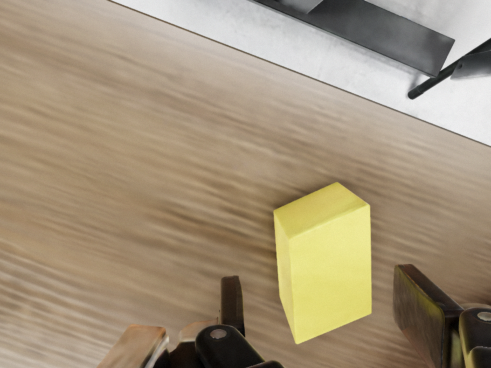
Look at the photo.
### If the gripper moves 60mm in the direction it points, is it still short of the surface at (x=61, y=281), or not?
No

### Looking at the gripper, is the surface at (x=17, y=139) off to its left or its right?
With respect to the fingers, the surface at (x=17, y=139) is located on the left.

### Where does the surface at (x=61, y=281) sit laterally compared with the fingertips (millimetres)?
To line the gripper up with the surface at (x=61, y=281), it needs to move 102mm left.

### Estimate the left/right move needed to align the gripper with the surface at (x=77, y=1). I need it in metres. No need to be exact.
Seen from the wrist camera, the surface at (x=77, y=1) is offset from the fingertips by 0.09m left.

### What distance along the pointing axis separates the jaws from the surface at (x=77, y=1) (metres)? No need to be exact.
Depth-wise, along the approach, the surface at (x=77, y=1) lies in front of the fingers by 0.03m.

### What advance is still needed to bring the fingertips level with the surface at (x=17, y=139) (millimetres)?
The forward distance from the fingertips along the gripper's pointing direction to the surface at (x=17, y=139) is 26mm.

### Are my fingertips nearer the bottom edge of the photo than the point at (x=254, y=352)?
No.

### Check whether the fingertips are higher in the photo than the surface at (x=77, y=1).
No.

